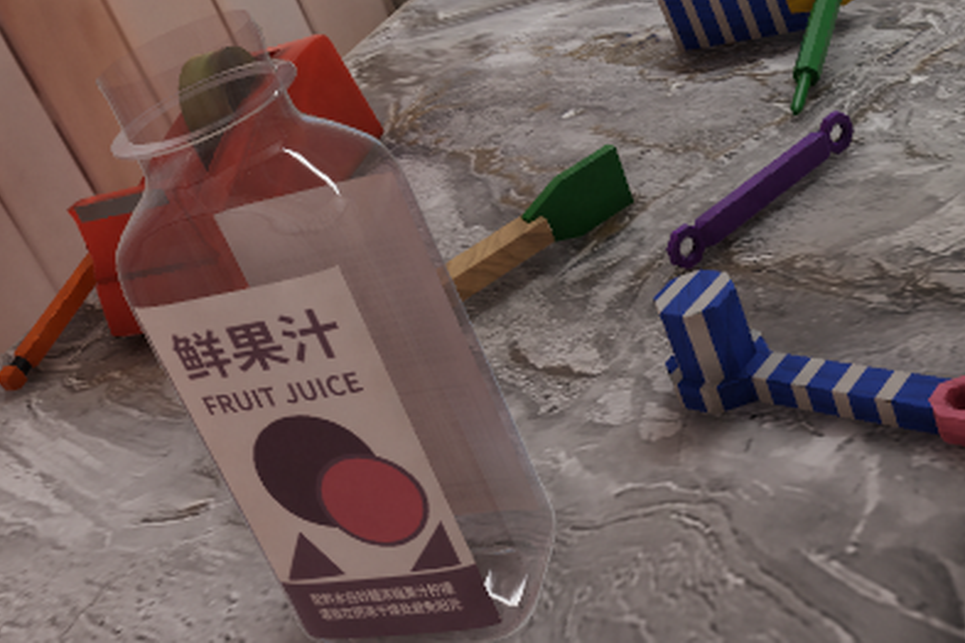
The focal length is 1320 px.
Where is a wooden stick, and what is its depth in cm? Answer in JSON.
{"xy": [543, 219], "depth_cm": 43.5}
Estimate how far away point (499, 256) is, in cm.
42.9
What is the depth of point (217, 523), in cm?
38.2
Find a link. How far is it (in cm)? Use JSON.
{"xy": [715, 231], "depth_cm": 40.3}
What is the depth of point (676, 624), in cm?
28.0
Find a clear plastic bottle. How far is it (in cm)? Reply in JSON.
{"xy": [315, 339], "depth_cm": 26.2}
